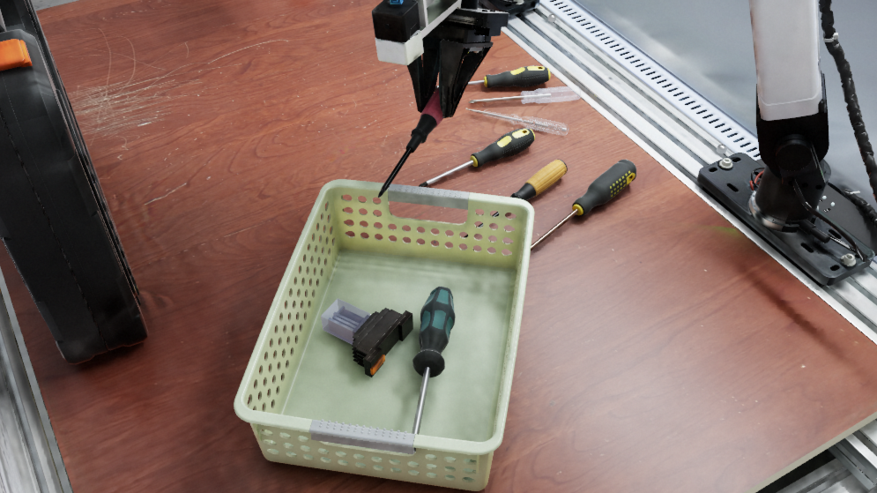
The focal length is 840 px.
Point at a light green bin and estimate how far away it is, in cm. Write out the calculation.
Position in the image: (345, 405)
Edge pixels: (268, 311), (517, 348)
Apparent size = √((517 − 268)² + (348 − 311)²) = 252 px
Physical size ≈ 21.4 cm
Distance = focal length × physical size / apparent size = 840 × 21.4 / 252 = 71.3 cm
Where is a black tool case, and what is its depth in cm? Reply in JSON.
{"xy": [75, 263], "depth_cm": 69.3}
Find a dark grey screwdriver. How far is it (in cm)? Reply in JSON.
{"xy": [611, 183], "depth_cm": 92.9}
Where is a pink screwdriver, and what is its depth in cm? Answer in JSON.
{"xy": [420, 130], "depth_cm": 80.1}
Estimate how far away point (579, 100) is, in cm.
108.2
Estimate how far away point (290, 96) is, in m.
1.08
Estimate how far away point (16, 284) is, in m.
0.86
